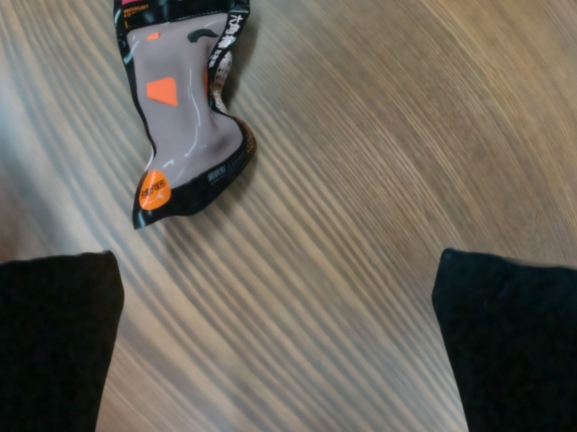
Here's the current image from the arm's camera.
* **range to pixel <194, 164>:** 148 mm
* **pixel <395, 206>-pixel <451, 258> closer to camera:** pixel <451, 258>
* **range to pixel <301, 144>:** 183 mm
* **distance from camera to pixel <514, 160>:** 192 mm
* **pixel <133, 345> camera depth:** 182 mm
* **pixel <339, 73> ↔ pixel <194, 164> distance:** 95 mm
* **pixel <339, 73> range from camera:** 183 mm
